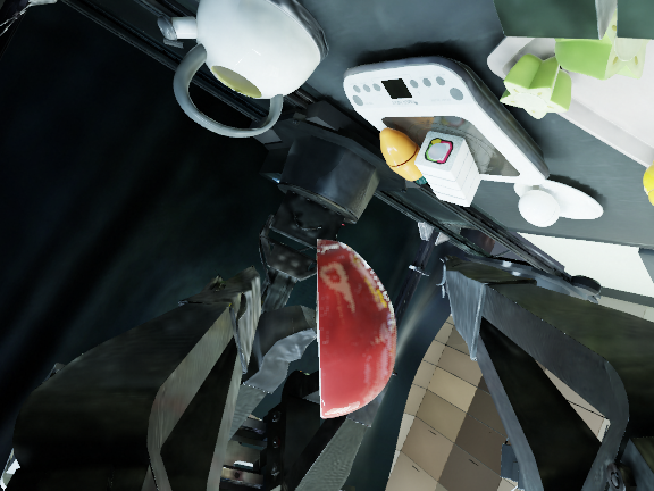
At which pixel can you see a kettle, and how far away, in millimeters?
(225, 32), 415 millimeters

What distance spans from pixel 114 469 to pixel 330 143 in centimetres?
58.1

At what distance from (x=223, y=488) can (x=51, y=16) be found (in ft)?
2.188

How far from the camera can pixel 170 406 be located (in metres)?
0.078

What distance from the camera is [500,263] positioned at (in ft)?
3.095

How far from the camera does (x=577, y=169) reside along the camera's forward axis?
48.0 cm

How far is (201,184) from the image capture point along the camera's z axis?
759 millimetres

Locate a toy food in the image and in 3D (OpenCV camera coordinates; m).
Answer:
(346,297), at (0.006, 0.015, 0.138)

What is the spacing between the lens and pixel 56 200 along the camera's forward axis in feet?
2.141

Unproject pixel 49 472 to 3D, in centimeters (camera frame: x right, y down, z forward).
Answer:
(-4.0, 3.3, 7.0)

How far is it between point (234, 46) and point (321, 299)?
1.144 feet

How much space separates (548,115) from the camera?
16.06 inches

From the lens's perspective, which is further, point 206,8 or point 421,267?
point 421,267

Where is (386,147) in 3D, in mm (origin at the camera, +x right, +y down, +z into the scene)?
(61, -100, 484)

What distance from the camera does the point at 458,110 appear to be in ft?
1.303

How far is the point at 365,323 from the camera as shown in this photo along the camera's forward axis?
0.138 meters

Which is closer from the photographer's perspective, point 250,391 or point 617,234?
point 250,391

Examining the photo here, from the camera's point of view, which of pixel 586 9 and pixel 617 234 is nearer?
pixel 586 9

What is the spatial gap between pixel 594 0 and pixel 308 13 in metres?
0.377
